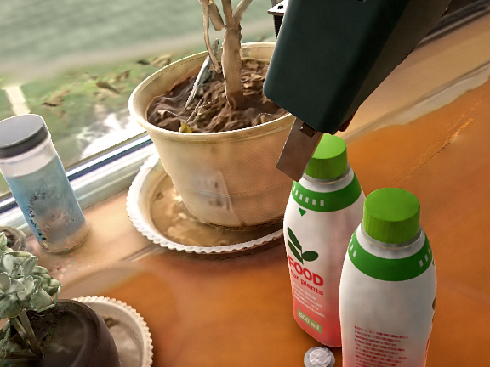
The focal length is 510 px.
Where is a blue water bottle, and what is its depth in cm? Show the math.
Pixel: (48, 211)
Edges: (21, 210), (71, 186)
Span in the image = sqrt((71 - 21)**2 + (210 - 186)**2) = 55 px
Actual span ~ 5.8 cm
Depth = focal length * actual span / span in the image = 510 * 5.8 / 55 = 53.8 cm
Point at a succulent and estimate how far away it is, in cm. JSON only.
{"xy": [46, 324], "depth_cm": 43.5}
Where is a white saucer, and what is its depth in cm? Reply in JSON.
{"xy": [152, 194], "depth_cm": 63.3}
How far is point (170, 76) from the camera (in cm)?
59.9
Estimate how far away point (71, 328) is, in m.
0.43
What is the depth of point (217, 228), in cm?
56.6
